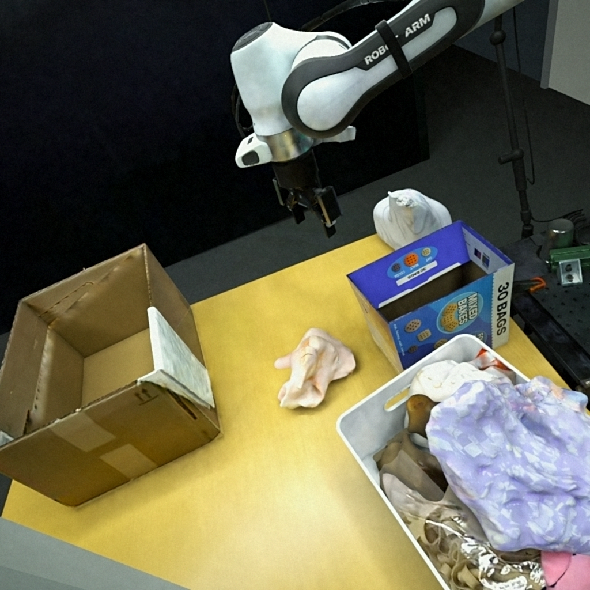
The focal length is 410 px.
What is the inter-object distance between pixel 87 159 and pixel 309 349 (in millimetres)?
1992

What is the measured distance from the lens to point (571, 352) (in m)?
0.82

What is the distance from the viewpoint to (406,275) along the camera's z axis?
2.746 ft

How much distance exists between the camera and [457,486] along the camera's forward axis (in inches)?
22.53

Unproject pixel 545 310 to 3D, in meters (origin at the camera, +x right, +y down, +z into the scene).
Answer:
(0.535, 0.033, 0.884)

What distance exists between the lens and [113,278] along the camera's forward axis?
1.11 metres

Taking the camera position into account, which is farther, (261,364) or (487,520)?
(261,364)

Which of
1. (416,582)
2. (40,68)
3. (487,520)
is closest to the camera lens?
(487,520)

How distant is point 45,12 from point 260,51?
186.2cm

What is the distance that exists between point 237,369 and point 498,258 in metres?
0.64

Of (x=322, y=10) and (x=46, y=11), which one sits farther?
(x=322, y=10)

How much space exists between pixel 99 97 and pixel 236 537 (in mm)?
2124

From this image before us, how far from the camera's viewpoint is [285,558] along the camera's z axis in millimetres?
723

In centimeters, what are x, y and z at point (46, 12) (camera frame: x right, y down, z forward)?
(-108.9, -123.7, 181.6)

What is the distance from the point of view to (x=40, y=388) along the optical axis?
3.235 ft

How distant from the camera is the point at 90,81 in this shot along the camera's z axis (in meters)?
2.02

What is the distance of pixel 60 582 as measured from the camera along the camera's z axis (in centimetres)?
10.2
